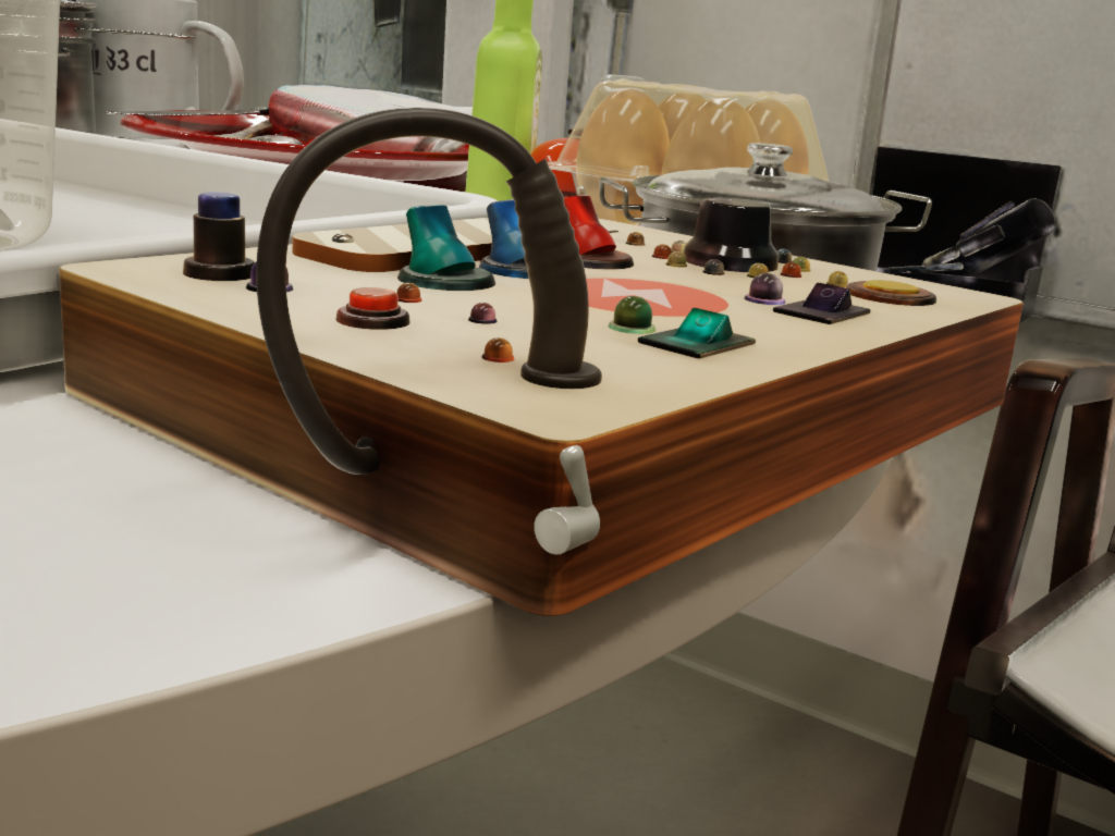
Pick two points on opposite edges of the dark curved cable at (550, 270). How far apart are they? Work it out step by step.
Physical size ~ 3.5 cm
Endpoints: (538, 162), (563, 374)
Apparent size = sqrt((563 - 538)**2 + (374 - 162)**2) = 213 px
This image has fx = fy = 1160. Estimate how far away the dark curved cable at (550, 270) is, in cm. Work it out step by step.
Depth = focal length * physical size / apparent size = 1160 * 3.5 / 213 = 19.1 cm
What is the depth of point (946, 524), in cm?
139.5
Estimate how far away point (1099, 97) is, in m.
1.20
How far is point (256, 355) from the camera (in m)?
0.21
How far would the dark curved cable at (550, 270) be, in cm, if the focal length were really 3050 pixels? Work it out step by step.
Depth = focal length * physical size / apparent size = 3050 * 3.5 / 213 = 50.1 cm
